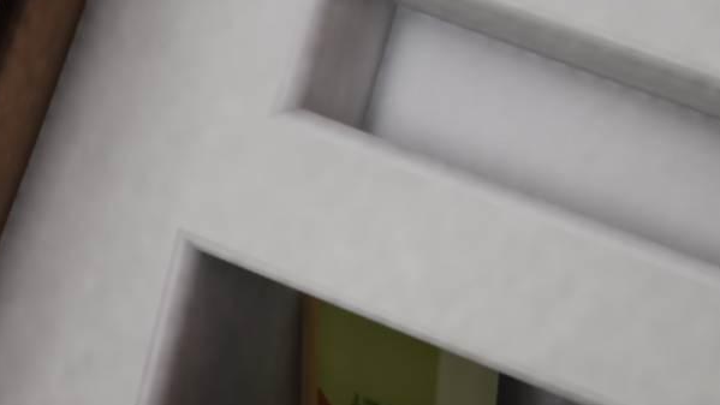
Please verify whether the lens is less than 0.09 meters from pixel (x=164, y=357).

No.

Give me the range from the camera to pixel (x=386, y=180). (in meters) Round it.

0.16

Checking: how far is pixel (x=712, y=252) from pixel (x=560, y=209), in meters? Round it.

0.03

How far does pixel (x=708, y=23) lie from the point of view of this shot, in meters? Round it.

0.15

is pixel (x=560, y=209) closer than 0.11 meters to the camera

No.

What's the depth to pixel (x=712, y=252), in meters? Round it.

0.18

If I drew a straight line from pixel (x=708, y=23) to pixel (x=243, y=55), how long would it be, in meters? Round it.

0.05

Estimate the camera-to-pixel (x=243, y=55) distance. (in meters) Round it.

0.17

